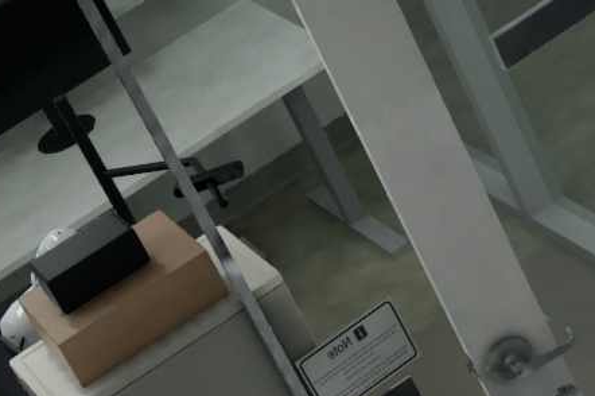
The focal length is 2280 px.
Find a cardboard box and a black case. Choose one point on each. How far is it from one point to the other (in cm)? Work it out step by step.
Cardboard box: at (187, 283), depth ≈ 397.6 cm
Black case: at (102, 261), depth ≈ 397.7 cm
Offset in the image plane ≈ 15.3 cm
Depth offset = 397.7 - 397.6 = 0.1 cm
Total distance = sqrt(offset in the image plane^2 + depth offset^2) = sqrt(15.3^2 + 0.1^2) = 15.3 cm
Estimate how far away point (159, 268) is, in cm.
398.6
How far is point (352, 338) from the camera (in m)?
4.08
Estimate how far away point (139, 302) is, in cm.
395.0
